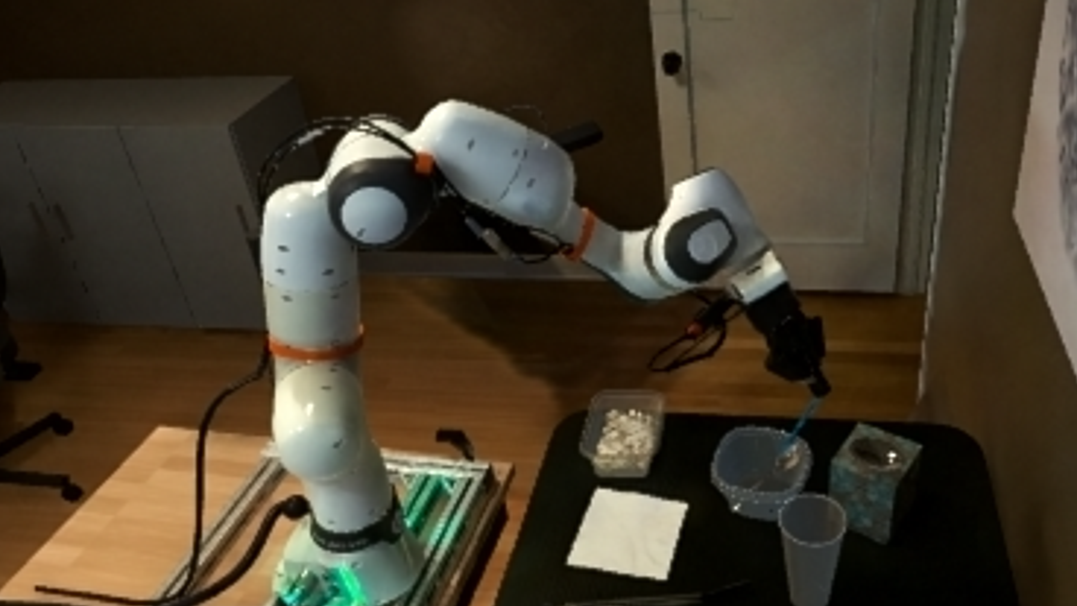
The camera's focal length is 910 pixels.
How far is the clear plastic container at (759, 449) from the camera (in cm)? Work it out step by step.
Actual span ~ 16.1 cm
Edge pixels: (714, 456), (801, 485)
Apparent span = sqrt((801 - 714)**2 + (485 - 456)**2) = 92 px
Depth = focal length * actual span / apparent span = 910 * 16.1 / 92 = 159.3 cm
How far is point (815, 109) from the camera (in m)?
3.017
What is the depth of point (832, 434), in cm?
171.1
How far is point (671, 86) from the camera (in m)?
3.038
